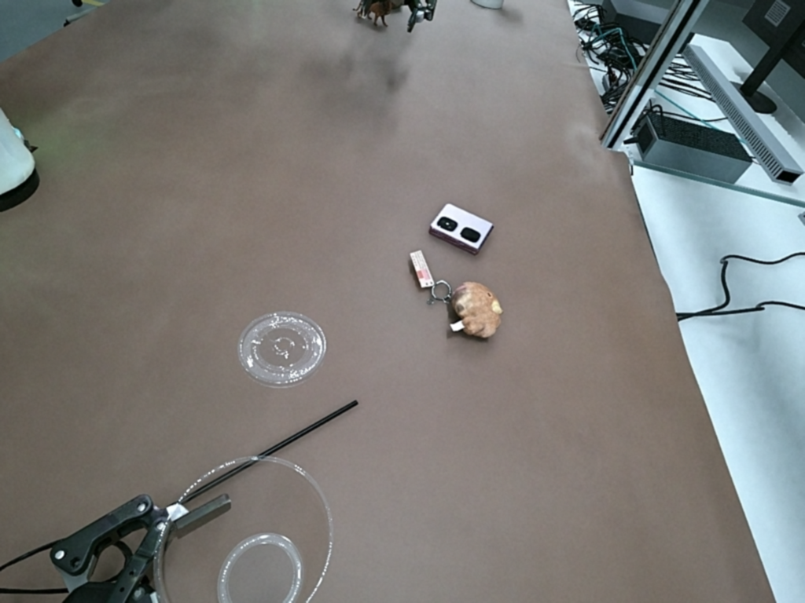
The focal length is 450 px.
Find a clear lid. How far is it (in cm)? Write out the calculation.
Location: (266, 367)
Opposite edges: (237, 349), (326, 349)
Size in the image = 326 − 237 = 89 px
Actual size ≈ 10.0 cm
Depth = focal length × actual size ÷ size in the image = 450 × 10.0 ÷ 89 = 50.6 cm
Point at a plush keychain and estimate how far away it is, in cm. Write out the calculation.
Location: (470, 298)
Opposite edges: (452, 304), (499, 314)
Size in the image = √((499 − 452)² + (314 − 304)²) = 48 px
Actual size ≈ 6.3 cm
Depth = focal length × actual size ÷ size in the image = 450 × 6.3 ÷ 48 = 59.1 cm
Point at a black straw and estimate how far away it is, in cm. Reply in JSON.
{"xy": [298, 435], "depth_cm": 47.1}
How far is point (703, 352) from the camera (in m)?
0.684
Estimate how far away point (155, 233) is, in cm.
61.9
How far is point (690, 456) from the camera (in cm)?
53.4
